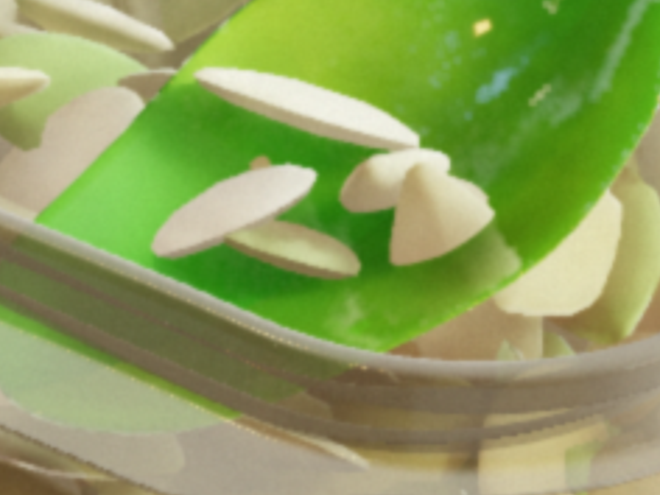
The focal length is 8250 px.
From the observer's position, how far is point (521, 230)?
1.818 ft

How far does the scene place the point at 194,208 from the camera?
1.838 feet

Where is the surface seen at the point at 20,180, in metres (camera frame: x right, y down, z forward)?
(-0.021, -0.005, 0.569)

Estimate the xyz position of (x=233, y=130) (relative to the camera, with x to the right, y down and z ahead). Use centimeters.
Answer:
(-0.7, -0.8, 56.5)

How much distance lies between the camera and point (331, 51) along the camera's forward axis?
567 millimetres

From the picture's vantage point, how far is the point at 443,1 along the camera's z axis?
568mm

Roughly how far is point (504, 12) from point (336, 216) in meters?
0.02

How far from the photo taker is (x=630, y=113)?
1.821 feet

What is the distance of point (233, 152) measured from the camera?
0.56 m

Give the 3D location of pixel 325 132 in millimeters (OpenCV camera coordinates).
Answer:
(0, -8, 562)

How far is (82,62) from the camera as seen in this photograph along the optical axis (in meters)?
0.58

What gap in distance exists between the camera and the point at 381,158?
0.56m

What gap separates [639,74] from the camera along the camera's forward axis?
55.7cm
